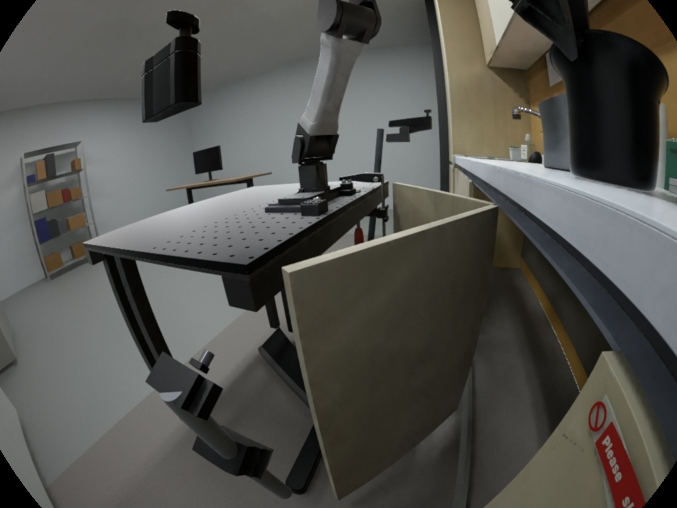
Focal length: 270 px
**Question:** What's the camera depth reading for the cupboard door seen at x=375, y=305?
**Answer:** 34.7 centimeters

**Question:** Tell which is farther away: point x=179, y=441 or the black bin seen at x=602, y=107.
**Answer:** Point x=179, y=441

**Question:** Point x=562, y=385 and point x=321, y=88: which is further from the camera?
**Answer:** Point x=562, y=385

